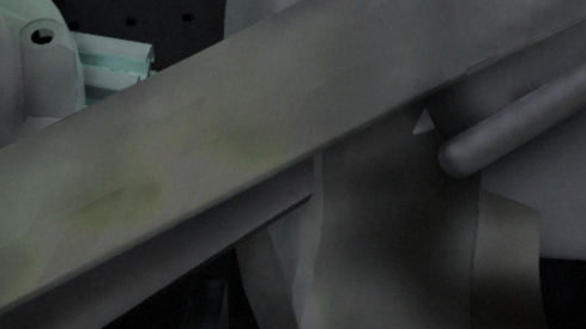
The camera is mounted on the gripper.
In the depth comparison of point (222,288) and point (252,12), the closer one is point (222,288).
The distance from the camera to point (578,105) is 162 mm.
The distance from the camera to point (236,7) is 209 mm.
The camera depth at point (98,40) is 261 mm.
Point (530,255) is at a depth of 152 mm.
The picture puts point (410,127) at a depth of 161 mm.
